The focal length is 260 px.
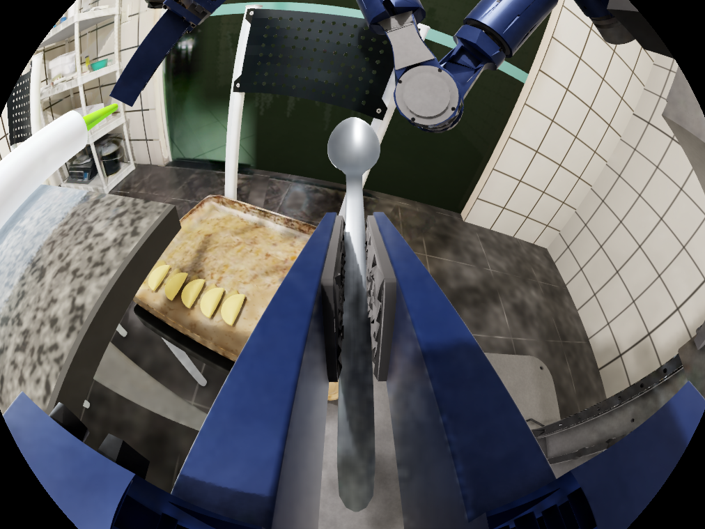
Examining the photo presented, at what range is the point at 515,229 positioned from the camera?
152.6cm

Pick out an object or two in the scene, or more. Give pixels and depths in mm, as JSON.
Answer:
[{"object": "finished raw pastry", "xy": [188, 295], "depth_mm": 361}, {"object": "white cylinder", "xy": [91, 120], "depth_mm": 151}]

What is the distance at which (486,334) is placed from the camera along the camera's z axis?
0.979 m

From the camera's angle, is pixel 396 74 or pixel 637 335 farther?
pixel 637 335

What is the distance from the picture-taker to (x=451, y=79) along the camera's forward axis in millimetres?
179

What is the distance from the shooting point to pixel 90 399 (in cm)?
45.8

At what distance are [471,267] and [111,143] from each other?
2.233 metres

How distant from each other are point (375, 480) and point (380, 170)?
141.6cm

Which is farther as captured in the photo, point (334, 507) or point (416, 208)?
point (416, 208)

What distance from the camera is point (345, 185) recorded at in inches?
59.06

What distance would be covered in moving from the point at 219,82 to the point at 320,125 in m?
0.630

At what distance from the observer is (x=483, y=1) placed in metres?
0.149

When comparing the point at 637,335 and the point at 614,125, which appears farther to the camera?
the point at 614,125

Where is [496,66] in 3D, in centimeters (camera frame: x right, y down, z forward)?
(15.1, -20.8, 19.2)

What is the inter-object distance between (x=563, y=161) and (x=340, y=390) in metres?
1.746

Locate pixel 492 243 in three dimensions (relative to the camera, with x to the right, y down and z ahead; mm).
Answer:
(856, -127, 1445)

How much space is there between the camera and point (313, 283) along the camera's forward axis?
0.134ft

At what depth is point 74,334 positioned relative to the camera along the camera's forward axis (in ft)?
0.210
